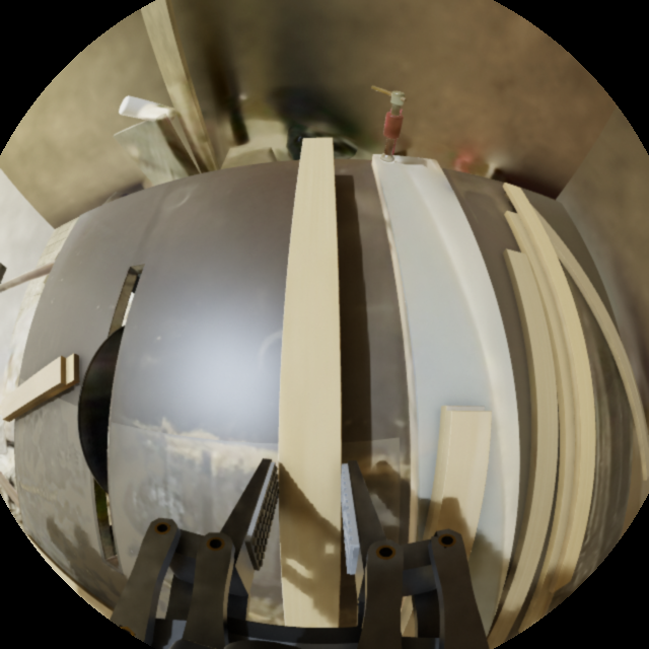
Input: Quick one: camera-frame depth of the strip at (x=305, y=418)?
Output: 126 mm
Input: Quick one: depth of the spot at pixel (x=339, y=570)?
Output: 91 mm
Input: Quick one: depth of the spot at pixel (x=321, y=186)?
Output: 191 mm
